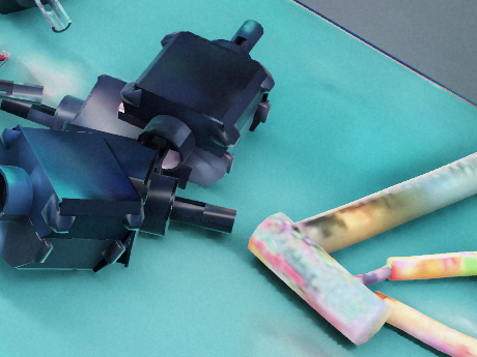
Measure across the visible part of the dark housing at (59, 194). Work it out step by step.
True size ≈ 7.2 cm
Endpoints: (56, 268), (63, 130)
Size in the image = √((63 - 56)² + (268 - 130)²) = 138 px
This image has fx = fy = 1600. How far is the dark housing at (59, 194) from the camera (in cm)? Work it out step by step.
Depth = focal length · true size / size in the image = 1600 · 7.2 / 138 = 83.5 cm
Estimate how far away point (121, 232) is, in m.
0.826
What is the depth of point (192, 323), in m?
0.834
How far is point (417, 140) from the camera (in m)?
0.943
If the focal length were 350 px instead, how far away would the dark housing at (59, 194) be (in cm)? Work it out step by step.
Depth = focal length · true size / size in the image = 350 · 7.2 / 138 = 18.3 cm
